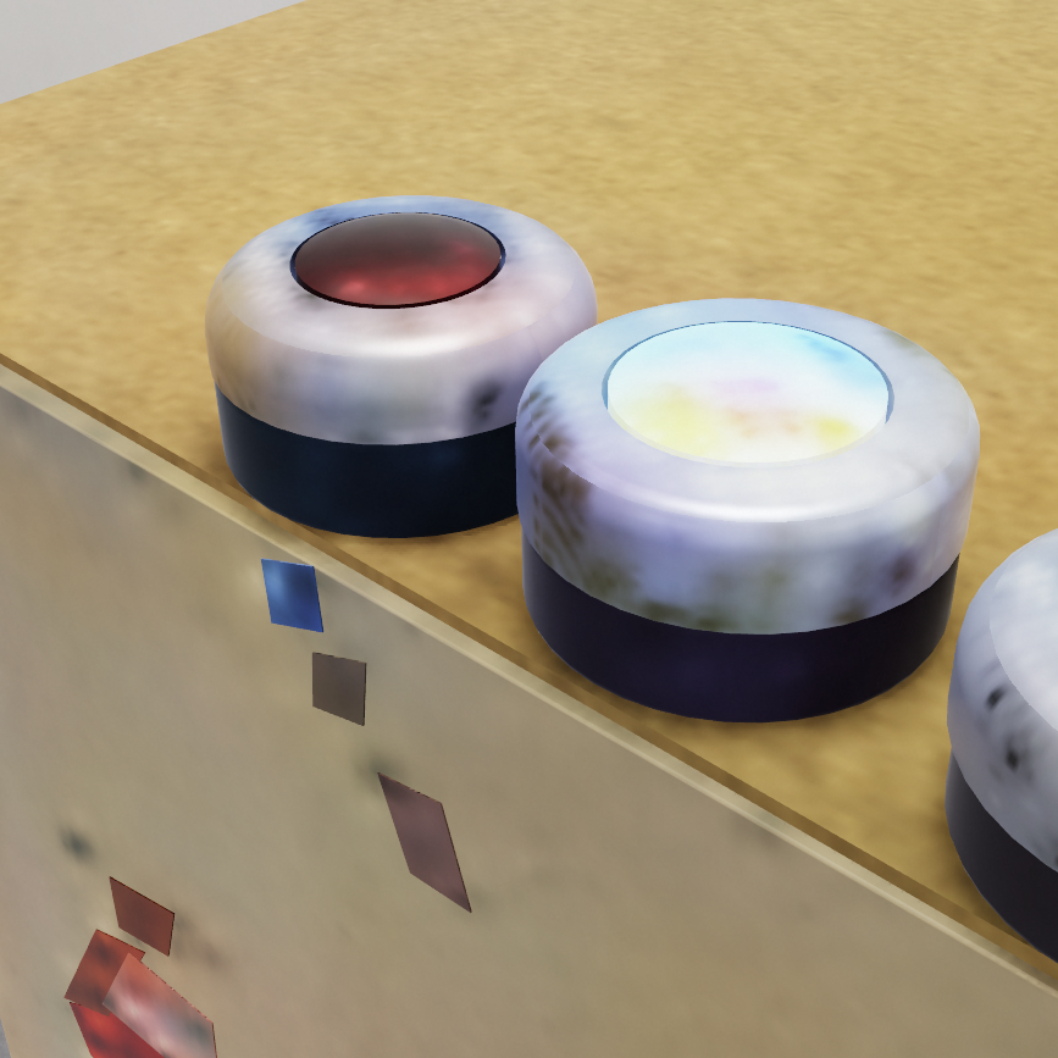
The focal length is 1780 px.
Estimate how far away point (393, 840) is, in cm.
33.9
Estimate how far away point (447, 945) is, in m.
0.34
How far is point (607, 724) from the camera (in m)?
0.28
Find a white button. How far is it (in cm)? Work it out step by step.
Pixel: (846, 590)
Opposite edges: (518, 510), (971, 510)
Size in the image = 971 - 518 = 453 px
True size ≈ 6.8 cm
Distance = focal length · true size / size in the image = 1780 · 6.8 / 453 = 26.7 cm
